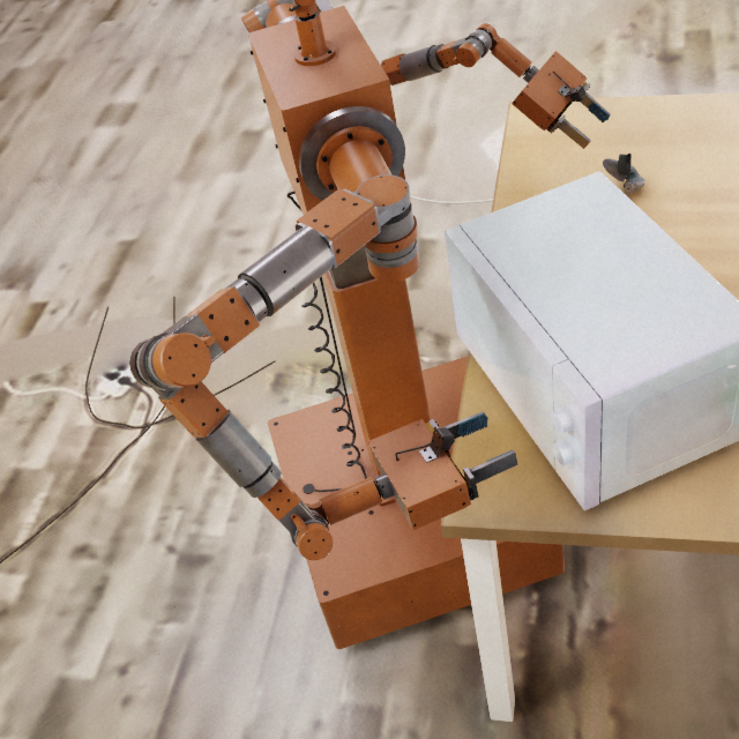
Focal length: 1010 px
Question: Looking at this photo, what's the depth of pixel 611,201? Answer in meters. Reply in plain English.
Answer: Estimated at 1.71 m.

Question: Say the depth of the white microwave located at 605,329. Answer in meters. Reply in plain English.
Answer: 1.51 m from the camera.

Question: Determine whether pixel 662,186 or pixel 699,462 is closer to the camera. Reply in plain English.
Answer: That would be pixel 699,462.

Question: Please compare pixel 422,403 and pixel 380,493 and say which is nearer to the camera. Reply in plain English.
Answer: The closer one is pixel 380,493.

Question: How far is pixel 713,314 from me, looking through this camera? Answer in meters. Reply in plain English.
Answer: That's 1.50 m.

